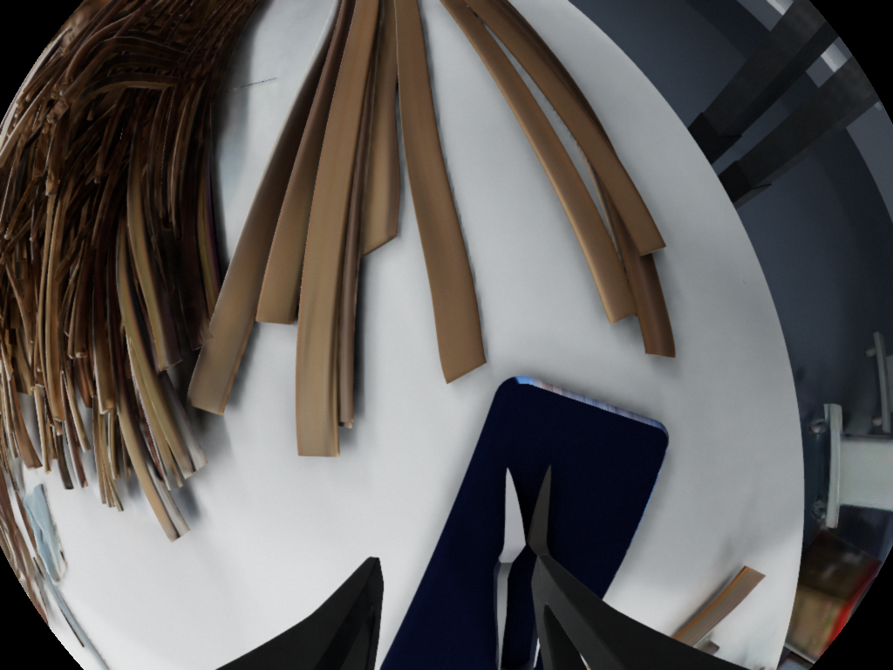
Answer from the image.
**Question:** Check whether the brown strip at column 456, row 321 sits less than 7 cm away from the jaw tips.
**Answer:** Nope.

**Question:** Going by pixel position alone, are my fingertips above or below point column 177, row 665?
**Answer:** Above.

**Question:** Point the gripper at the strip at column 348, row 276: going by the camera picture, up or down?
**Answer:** Up.

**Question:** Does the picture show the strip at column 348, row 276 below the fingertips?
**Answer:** Nope.

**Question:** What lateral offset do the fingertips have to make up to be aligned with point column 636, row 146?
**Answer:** Right 10.5 cm.

